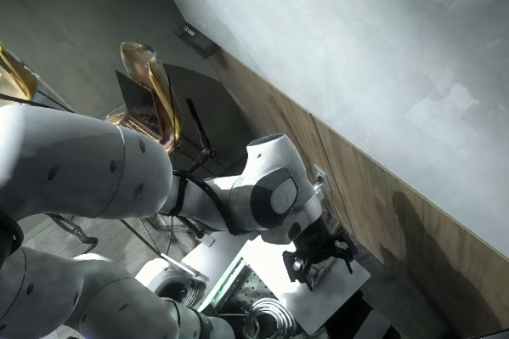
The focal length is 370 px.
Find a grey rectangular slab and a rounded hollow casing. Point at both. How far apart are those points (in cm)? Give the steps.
Grey rectangular slab: at (370, 329), depth ≈ 82.7 cm
Rounded hollow casing: at (158, 280), depth ≈ 96.9 cm
Difference in the image plane ≈ 54.3 cm
Depth difference = 96.9 − 82.7 = 14.2 cm
Total distance = √(difference in the image plane² + depth difference²) = √(54.3² + 14.2²) = 56.1 cm
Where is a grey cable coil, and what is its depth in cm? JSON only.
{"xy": [249, 319], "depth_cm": 90.6}
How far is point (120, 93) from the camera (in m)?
1.66
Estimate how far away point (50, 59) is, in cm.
142.7
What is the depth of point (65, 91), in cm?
151.8
